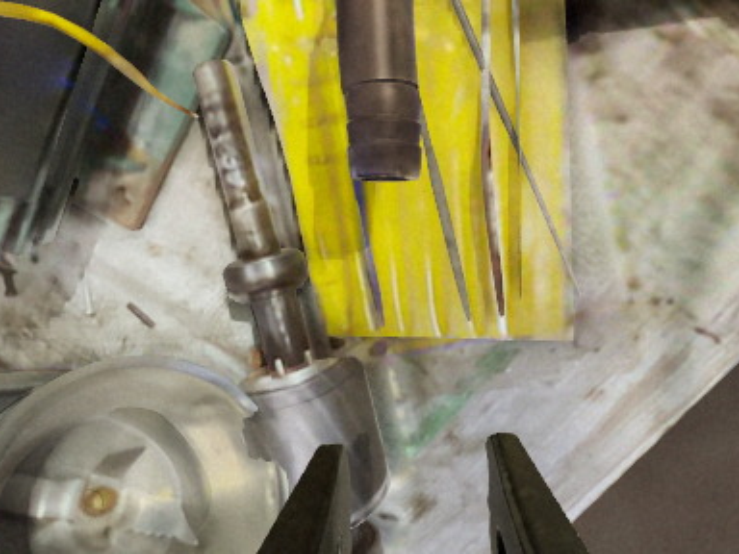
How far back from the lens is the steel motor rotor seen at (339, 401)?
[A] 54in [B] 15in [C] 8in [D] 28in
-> C
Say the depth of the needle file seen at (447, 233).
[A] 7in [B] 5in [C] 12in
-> A
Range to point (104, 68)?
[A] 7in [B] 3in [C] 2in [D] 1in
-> A
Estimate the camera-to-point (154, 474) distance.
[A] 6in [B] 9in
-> B
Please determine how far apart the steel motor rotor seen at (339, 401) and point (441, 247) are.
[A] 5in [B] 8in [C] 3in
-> C
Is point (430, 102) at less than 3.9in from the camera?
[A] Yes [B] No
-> B
